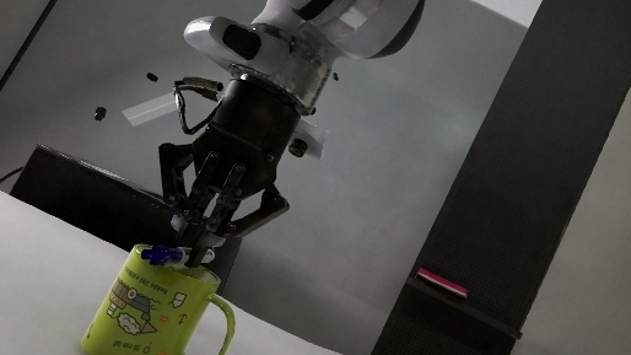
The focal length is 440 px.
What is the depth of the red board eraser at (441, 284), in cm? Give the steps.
Real span ≈ 13.4 cm
Edges: (417, 272), (466, 297)
Span in the image = √((466 − 417)² + (297 − 272)²) = 55 px
Distance from the camera = focal length × real span ÷ span in the image = 440 × 13.4 ÷ 55 = 107.2 cm
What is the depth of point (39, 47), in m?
1.166
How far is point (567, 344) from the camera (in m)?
1.136
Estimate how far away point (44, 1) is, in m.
1.192
